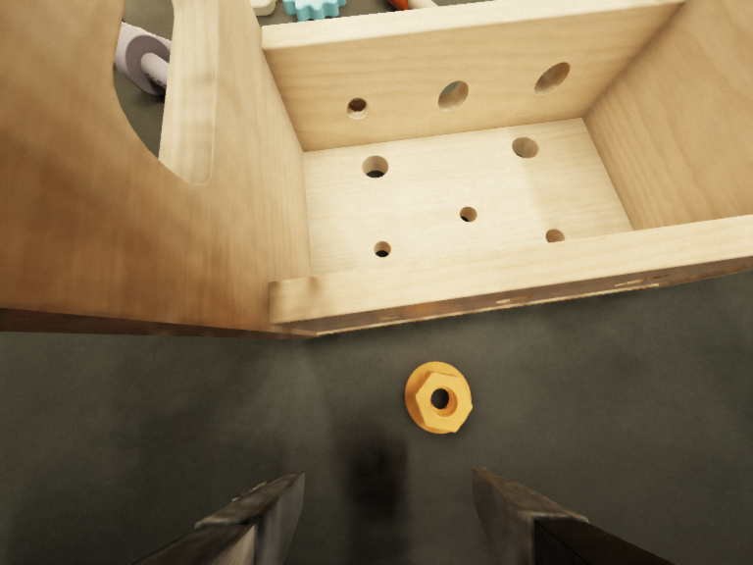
Lateral offset direction of the orange ring nut near (448, 416) relative to the TCP: left or right?
(A) right
(B) left
Answer: A
Estimate the straight-line distance from the gripper tips to the spot at pixel (280, 152).
(A) 199 millimeters
(B) 130 millimeters
Answer: B
How much left-right adjustment before the fingers are lined up with the spot at pixel (447, 419)?
(A) left by 29 millimeters
(B) right by 29 millimeters
Answer: B
How far must the arm move sideways so the gripper is aligned with the spot at pixel (322, 462)?
(A) right by 31 millimeters
(B) left by 31 millimeters
Answer: B
How far must the jaws travel forward to reach the level of the orange ring nut near (448, 416)?
(A) 48 millimeters
(B) 32 millimeters
Answer: B
